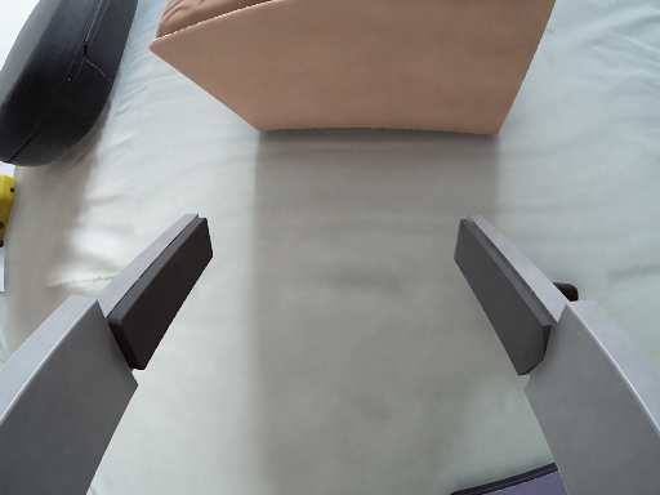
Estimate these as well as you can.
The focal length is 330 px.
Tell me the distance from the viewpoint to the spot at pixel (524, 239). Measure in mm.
149 mm.
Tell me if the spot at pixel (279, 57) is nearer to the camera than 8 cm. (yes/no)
No.
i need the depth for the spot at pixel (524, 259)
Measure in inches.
2.4 in.
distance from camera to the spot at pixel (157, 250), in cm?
6.6 cm.
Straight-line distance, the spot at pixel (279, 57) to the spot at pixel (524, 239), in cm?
14.3 cm.
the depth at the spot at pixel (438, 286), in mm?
158 mm.
